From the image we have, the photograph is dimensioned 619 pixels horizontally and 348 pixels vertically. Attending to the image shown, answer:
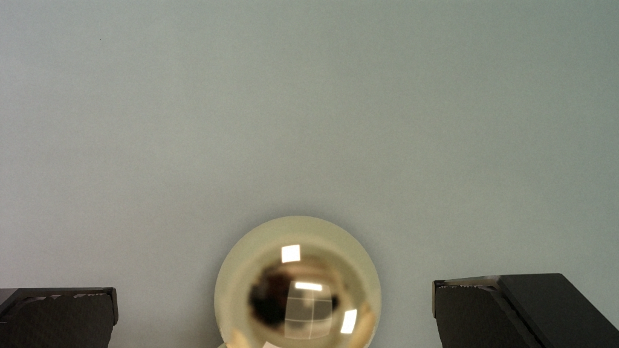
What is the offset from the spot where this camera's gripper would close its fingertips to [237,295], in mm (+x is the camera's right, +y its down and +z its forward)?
(-8, 1, 13)

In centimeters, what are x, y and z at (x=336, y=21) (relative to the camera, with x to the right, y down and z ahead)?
(0.5, -3.1, 13.3)

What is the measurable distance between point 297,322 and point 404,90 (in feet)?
0.177

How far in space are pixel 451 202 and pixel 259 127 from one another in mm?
43

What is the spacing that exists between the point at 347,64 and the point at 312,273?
0.151ft

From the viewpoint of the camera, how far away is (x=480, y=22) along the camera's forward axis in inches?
5.27

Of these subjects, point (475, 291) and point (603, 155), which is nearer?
point (475, 291)

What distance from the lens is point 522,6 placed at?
5.26 inches

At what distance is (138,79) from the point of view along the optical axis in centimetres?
13.3

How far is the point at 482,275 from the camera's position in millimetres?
141

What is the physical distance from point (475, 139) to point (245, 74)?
0.162 feet

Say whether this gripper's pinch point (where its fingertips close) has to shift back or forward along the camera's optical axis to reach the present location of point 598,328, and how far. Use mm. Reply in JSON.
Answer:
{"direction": "back", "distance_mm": 44}

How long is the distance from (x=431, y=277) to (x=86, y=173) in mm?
76

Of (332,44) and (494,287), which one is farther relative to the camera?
(332,44)

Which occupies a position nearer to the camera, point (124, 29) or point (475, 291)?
point (475, 291)

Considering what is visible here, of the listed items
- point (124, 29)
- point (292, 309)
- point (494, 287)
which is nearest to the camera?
point (494, 287)

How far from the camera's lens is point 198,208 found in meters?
0.137

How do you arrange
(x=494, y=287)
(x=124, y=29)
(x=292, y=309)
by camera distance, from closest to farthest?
(x=494, y=287) < (x=292, y=309) < (x=124, y=29)

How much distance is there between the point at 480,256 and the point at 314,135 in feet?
0.144

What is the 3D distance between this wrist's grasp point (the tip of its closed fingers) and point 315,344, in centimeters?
1.4

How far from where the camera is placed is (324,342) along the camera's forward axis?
0.361 feet

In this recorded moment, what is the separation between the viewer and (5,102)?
0.133 meters

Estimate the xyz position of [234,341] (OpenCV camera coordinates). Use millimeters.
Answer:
(-13, 29, 114)

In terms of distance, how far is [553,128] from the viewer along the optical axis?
13.7cm

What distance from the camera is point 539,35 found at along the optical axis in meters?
0.135

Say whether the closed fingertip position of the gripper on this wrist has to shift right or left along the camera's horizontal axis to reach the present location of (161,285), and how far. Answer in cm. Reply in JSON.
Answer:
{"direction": "left", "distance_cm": 2.7}

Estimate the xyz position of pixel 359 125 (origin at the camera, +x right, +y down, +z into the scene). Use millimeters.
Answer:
(10, -10, 136)
